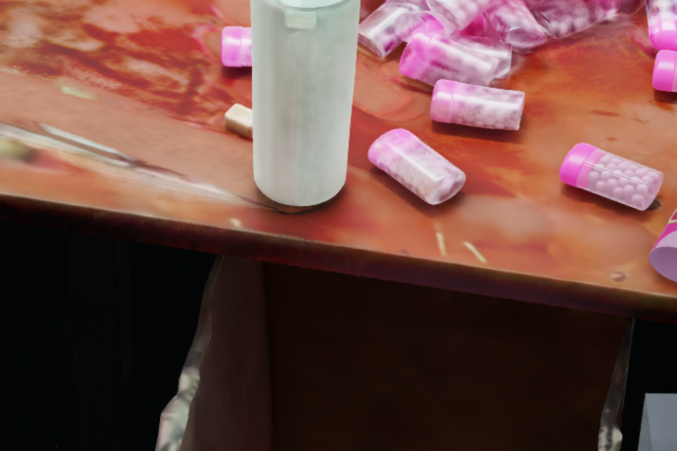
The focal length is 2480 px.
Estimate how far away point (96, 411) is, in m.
2.051
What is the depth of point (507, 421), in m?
1.933
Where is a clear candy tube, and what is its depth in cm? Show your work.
Location: (624, 175)
Opposite edges: (564, 159), (658, 193)
Size in pixels = √((658 - 564)² + (193 - 159)²) = 100 px
Physical size ≈ 6.7 cm
Depth = focal length × physical size / size in pixels = 2480 × 6.7 / 100 = 166.2 cm
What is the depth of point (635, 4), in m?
1.835
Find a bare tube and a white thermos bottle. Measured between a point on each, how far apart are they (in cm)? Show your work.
Bare tube: at (463, 107), depth ≈ 171.8 cm
White thermos bottle: at (312, 156), depth ≈ 162.3 cm
Gap across the image ≈ 10.8 cm
Depth gap = 171.8 - 162.3 = 9.5 cm
Straight-line distance = √(gap across the image² + depth gap²) = √(10.8² + 9.5²) = 14.4 cm
